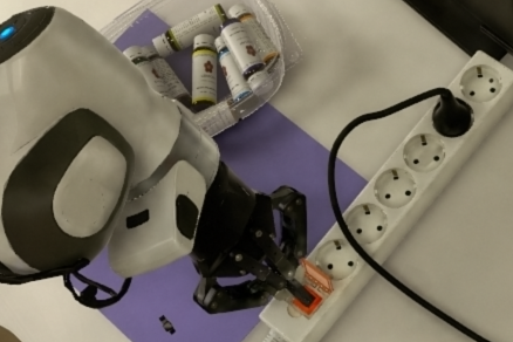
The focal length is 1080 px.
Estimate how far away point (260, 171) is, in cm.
104.7
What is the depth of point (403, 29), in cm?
106.8
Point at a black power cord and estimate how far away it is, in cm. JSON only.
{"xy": [342, 221], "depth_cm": 94.0}
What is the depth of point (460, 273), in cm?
98.0
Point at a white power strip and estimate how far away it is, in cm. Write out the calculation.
Pixel: (433, 165)
Edges: (407, 135), (454, 174)
Apparent span = sqrt((454 - 407)^2 + (174 - 135)^2) = 61 px
Physical span ≈ 5.8 cm
Distance from the camera = focal length * physical span / apparent span = 1080 * 5.8 / 61 = 102.7 cm
